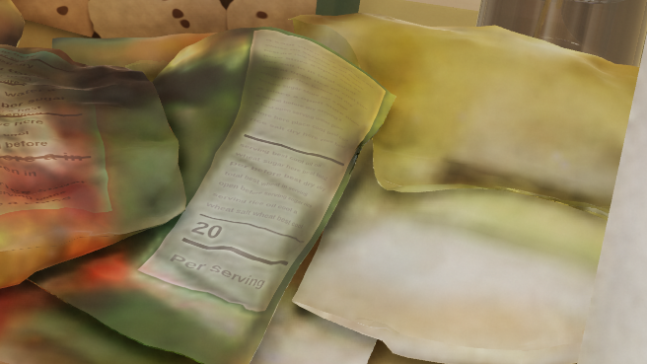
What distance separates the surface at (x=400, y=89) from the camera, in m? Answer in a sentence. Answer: The camera is 1.60 meters from the surface at (x=400, y=89).
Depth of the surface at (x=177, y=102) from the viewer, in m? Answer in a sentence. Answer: It's 1.60 meters away.
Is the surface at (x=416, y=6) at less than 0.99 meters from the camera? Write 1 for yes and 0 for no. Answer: 0
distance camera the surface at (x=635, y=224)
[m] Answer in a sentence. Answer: I'd estimate 1.42 meters.
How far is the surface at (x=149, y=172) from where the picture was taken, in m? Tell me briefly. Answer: 1.55 meters, roughly.
